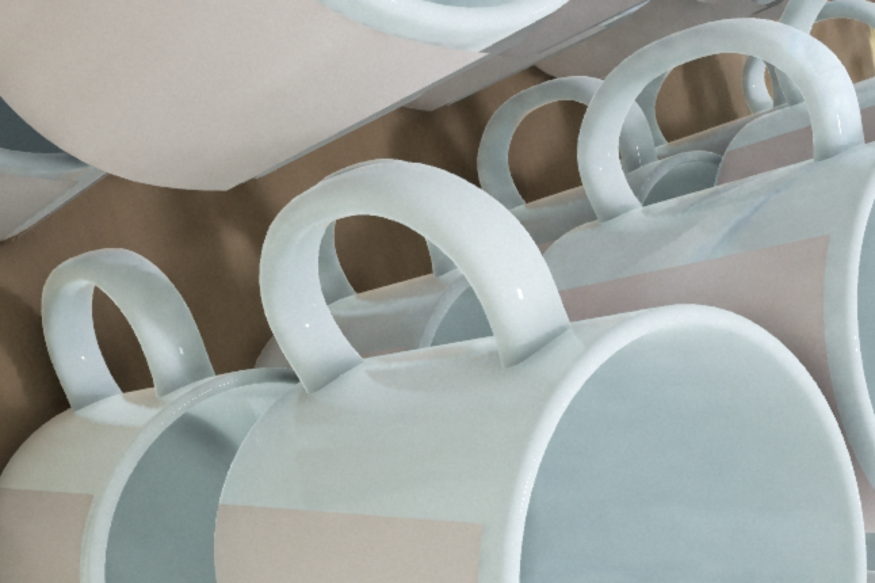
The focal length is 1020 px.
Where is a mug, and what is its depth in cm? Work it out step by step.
Position in the image: (686, 505)
Opposite edges: (245, 438), (865, 544)
Size in pixels = √((865 - 245)² + (544 - 438)²) = 629 px
Physical size ≈ 11.9 cm
Depth = focal length · physical size / size in pixels = 1020 · 11.9 / 629 = 19.3 cm
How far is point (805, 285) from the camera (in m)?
0.189
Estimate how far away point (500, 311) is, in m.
0.152
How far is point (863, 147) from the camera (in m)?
0.205
